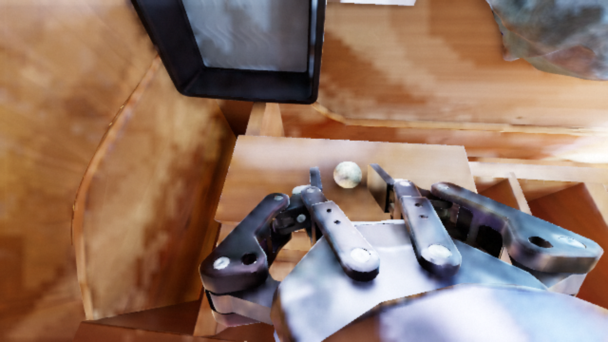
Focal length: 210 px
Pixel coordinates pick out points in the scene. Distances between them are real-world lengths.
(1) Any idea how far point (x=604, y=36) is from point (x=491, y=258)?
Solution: 235 mm
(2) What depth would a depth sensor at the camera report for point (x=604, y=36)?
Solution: 162 mm
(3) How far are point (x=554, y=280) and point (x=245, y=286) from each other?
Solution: 102 mm
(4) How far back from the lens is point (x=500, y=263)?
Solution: 69 mm
